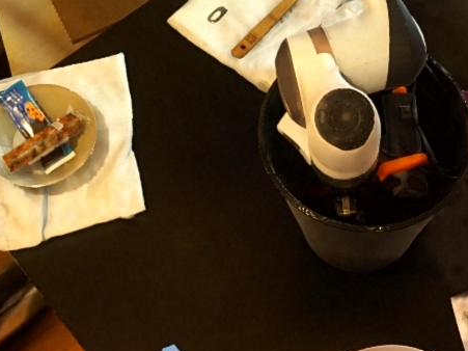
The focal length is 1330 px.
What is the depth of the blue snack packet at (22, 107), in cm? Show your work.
Actual span ≈ 4.3 cm
Opposite edges: (9, 117), (34, 100)
Span in pixels = √((34 − 9)² + (117 − 100)²) = 30 px
Depth = focal length × actual span ÷ span in pixels = 1330 × 4.3 ÷ 30 = 190.6 cm
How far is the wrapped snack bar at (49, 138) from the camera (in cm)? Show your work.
Actual span ≈ 14.8 cm
Opposite edges: (0, 169), (88, 114)
Span in pixels = √((88 − 0)² + (169 − 114)²) = 104 px
Depth = focal length × actual span ÷ span in pixels = 1330 × 14.8 ÷ 104 = 189.3 cm
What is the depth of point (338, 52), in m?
1.57
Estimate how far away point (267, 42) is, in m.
2.05
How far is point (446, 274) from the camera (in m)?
1.86
